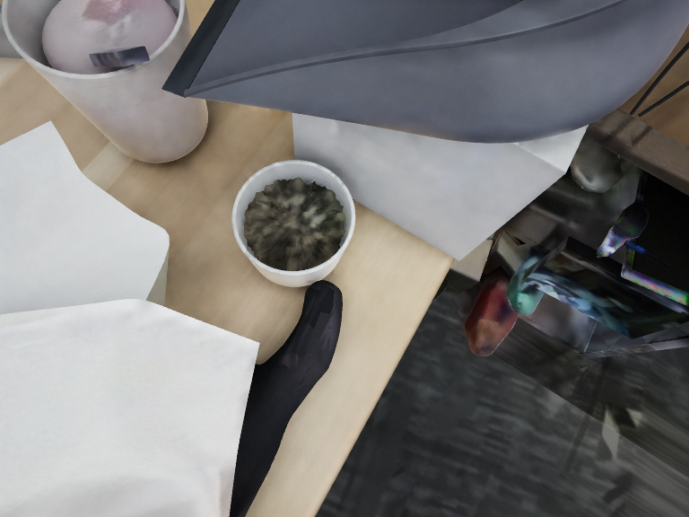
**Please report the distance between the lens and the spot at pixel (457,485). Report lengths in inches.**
About 48.9 in

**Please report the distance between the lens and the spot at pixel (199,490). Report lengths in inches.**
About 7.5 in

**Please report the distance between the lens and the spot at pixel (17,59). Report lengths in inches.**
About 14.5 in

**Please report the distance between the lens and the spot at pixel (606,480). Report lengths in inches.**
About 50.6 in

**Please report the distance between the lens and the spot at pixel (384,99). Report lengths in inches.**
About 6.7 in

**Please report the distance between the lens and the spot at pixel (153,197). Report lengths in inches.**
About 13.5 in

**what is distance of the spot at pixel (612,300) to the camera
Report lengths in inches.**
About 36.1 in

